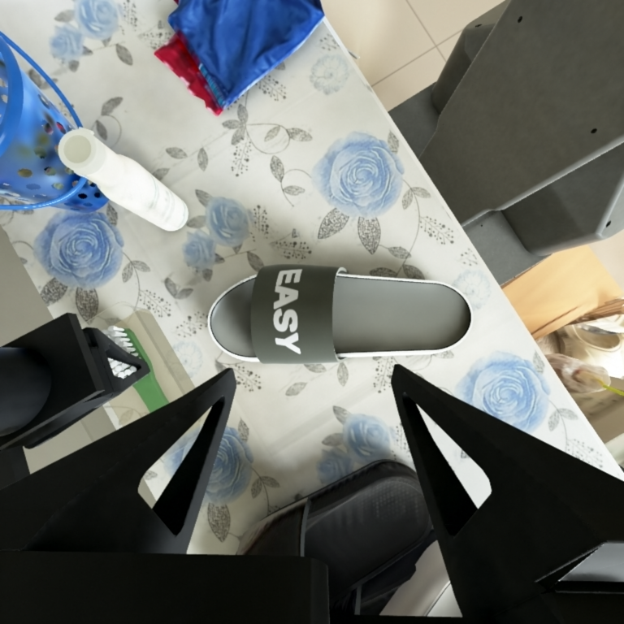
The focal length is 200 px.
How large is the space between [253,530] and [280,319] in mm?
246

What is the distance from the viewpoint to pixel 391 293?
22.4 cm

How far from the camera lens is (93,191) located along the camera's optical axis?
233 mm

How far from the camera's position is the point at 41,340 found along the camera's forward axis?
0.144 metres

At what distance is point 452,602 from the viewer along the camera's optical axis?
0.201 m

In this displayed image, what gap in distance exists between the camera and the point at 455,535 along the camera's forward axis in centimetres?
6.8

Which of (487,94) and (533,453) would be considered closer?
(533,453)

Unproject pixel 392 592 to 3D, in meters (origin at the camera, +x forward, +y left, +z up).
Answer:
(0.222, -0.088, -0.310)

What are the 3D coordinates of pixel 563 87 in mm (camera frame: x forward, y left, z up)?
(203, -254, 227)

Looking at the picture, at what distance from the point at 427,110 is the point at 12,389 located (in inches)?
31.05

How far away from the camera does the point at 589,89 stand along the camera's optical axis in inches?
7.50

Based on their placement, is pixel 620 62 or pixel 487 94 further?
pixel 487 94

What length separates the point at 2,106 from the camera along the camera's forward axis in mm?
205

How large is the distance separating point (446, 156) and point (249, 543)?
2.000 feet

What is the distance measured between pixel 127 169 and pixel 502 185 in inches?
18.24

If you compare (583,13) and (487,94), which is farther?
(487,94)

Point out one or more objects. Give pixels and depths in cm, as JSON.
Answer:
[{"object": "red cloth", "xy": [179, 62], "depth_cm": 25.4}, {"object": "white bottle", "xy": [150, 200], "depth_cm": 19.8}, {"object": "blue basket", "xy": [32, 112], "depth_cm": 16.6}]

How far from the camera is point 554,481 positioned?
0.135ft
